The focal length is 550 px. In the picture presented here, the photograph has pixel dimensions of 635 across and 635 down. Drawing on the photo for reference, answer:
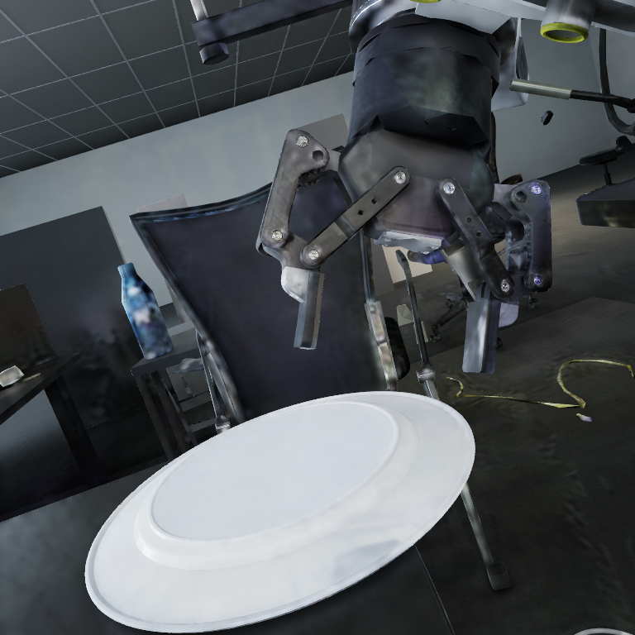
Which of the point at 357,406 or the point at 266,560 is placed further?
the point at 357,406

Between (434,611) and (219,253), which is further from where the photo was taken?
(219,253)

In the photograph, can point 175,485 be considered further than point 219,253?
No

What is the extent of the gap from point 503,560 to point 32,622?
115.5 centimetres

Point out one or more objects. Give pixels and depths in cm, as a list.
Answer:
- white plate [247, 499]: 23.8 cm
- blue bottle [136, 287]: 209.4 cm

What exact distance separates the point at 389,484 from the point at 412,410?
0.248ft

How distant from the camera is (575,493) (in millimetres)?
1314

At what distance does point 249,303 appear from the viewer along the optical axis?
3.701 feet

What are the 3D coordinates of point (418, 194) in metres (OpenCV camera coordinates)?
(0.051, -0.062, 0.274)

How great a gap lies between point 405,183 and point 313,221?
84.7 centimetres

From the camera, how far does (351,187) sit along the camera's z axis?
0.27 meters

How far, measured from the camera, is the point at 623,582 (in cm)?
102.6

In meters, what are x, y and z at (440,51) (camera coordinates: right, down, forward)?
(0.057, -0.124, 0.255)

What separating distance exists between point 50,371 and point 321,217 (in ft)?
4.40

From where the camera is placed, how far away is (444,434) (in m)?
0.26

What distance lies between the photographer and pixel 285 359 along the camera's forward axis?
115.0 centimetres

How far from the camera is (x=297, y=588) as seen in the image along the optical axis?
0.609 ft

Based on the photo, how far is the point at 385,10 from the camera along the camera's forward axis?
26.9cm
